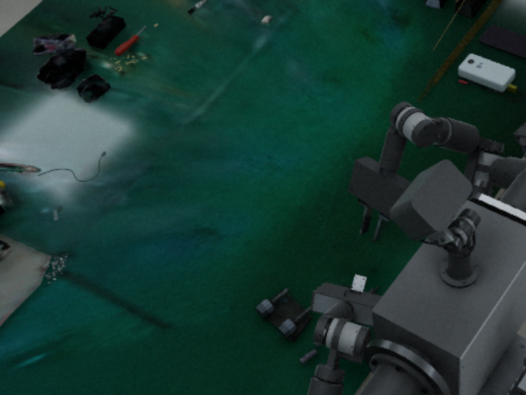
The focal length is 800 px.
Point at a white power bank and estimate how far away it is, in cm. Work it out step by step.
Pixel: (470, 66)
Edge pixels: (462, 63), (511, 82)
Size in the image = sqrt((511 - 462)^2 + (82 - 63)^2) = 53 px
True size: about 15.5 cm
Depth = focal length * true size / size in the image = 800 * 15.5 / 53 = 234.0 cm
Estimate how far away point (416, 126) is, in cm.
163.7
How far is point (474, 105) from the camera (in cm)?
222.5
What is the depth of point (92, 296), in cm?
197.3
